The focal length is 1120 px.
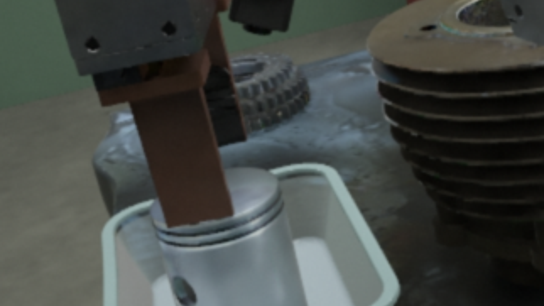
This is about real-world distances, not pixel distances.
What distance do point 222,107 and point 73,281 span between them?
5.943 ft

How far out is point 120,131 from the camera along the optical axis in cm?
79.0

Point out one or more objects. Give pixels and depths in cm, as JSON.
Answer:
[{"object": "metal gear", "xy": [269, 70], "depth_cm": 74.7}]

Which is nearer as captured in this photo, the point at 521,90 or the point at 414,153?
the point at 521,90

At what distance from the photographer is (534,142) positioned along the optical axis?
0.42 metres

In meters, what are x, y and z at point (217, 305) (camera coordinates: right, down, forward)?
(-0.023, 0.063, 0.459)

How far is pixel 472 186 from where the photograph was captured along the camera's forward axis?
44.8cm

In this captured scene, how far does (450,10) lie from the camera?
1.539 feet

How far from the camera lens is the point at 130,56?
14.91 inches

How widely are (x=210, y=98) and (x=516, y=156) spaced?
144mm

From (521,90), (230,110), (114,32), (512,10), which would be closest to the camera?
(512,10)

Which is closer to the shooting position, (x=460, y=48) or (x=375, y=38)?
(x=460, y=48)

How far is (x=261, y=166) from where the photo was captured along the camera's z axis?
0.67 meters

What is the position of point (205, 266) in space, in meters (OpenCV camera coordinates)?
(-0.027, 0.046, 0.453)

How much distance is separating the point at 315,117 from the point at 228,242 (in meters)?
0.29

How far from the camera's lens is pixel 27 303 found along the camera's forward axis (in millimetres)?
2198

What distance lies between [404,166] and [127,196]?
0.17 metres

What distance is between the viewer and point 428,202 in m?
0.57
